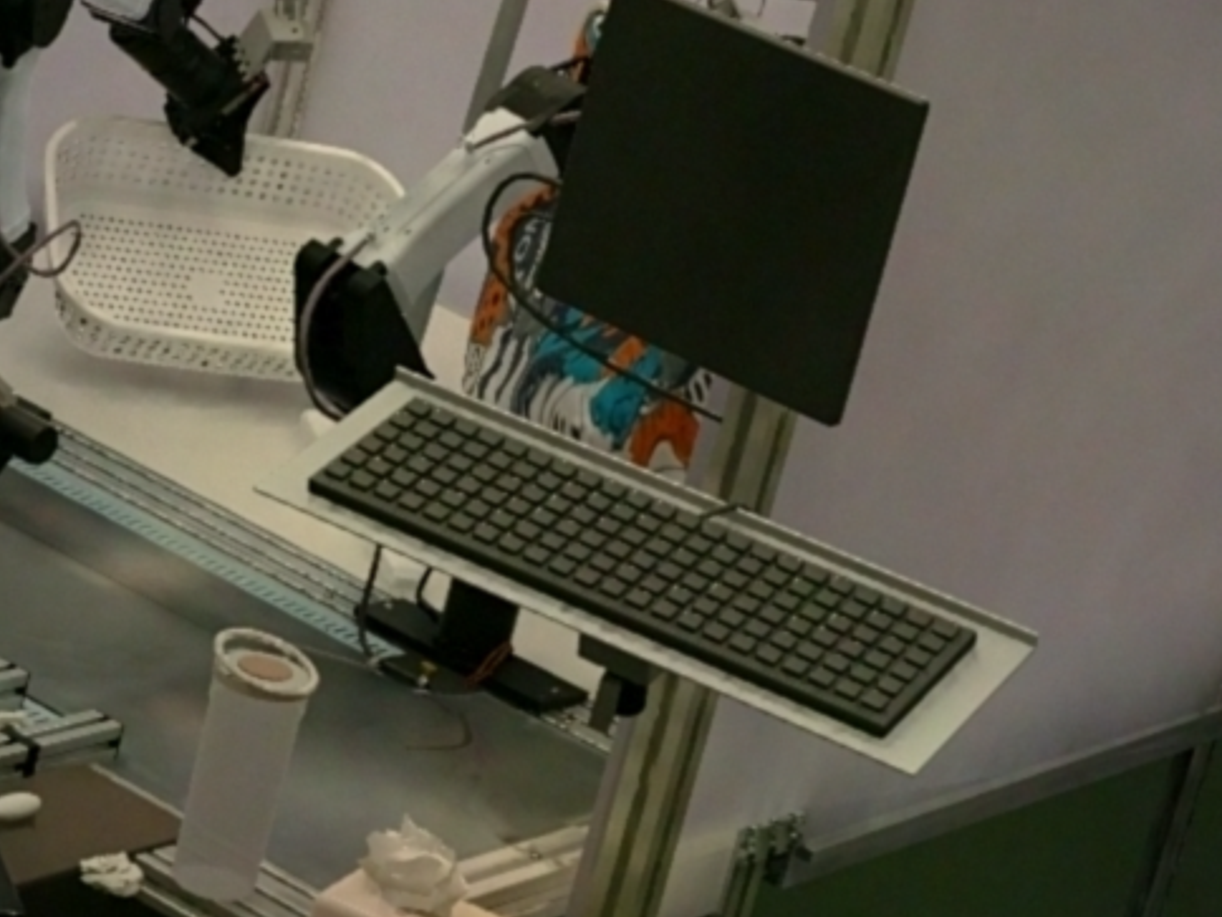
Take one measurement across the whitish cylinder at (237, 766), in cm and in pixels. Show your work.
Physical span ≈ 6.2 cm
Endpoints: (196, 758), (284, 775)
Span in the image = √((284 − 196)² + (775 − 758)²) = 90 px
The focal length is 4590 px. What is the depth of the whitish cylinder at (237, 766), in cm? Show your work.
Distance = focal length × physical span ÷ span in the image = 4590 × 6.2 ÷ 90 = 316.2 cm
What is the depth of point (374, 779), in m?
3.470
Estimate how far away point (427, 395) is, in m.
3.097
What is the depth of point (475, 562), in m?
2.928
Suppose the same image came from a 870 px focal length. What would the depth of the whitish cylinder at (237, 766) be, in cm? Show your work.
Distance = focal length × physical span ÷ span in the image = 870 × 6.2 ÷ 90 = 59.9 cm
